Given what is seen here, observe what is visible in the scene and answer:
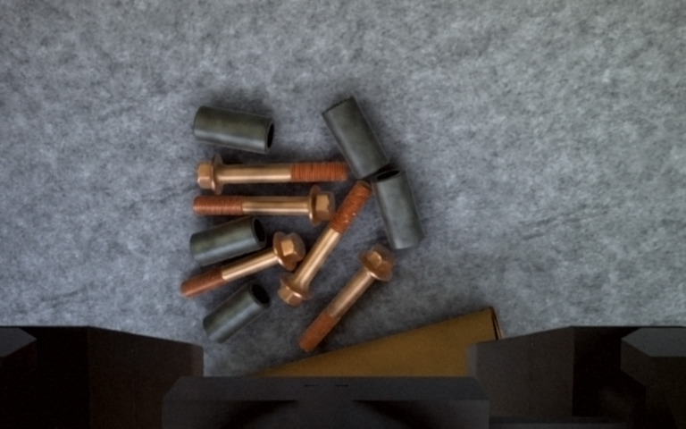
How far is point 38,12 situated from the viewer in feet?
0.954

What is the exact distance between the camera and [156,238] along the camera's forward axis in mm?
321

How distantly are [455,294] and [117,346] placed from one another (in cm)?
20.8

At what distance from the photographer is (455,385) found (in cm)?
9.1

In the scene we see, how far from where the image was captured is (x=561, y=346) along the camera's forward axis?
127 millimetres

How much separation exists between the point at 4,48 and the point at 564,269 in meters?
0.307

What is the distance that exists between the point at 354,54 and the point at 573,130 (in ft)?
0.359

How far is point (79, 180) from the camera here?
316 millimetres

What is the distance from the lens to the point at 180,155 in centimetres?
30.5

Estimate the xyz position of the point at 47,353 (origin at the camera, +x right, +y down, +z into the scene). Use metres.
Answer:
(-0.061, 0.029, 0.121)

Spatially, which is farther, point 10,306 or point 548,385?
point 10,306

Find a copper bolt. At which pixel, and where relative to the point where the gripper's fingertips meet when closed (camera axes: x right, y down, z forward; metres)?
(292,243), offset (-0.023, -0.033, 0.101)

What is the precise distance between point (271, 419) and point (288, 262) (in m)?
0.215

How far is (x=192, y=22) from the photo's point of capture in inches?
11.14

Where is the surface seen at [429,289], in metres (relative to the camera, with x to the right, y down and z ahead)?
(0.046, 0.040, 0.310)

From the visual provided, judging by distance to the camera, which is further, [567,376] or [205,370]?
[205,370]

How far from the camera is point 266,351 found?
13.15 inches

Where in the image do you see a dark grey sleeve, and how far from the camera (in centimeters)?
(395, 208), 27.9 centimeters

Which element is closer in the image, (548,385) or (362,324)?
(548,385)
